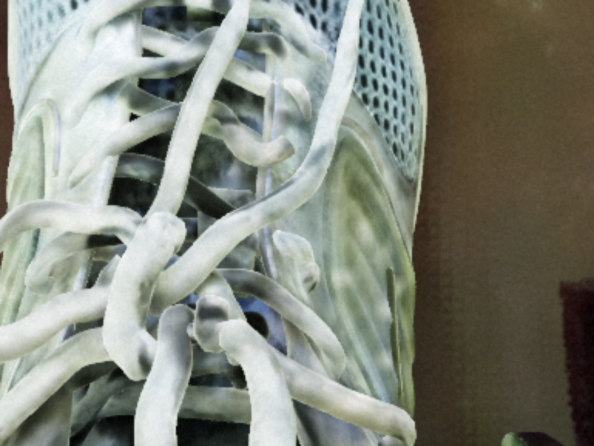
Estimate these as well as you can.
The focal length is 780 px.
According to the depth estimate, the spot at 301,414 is 11.2 centimeters from the camera.
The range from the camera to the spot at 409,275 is 17.1 centimeters.
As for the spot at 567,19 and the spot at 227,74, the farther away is the spot at 567,19.
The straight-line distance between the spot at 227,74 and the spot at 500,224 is 11.1 centimeters.
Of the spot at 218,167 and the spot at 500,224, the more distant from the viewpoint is the spot at 500,224.
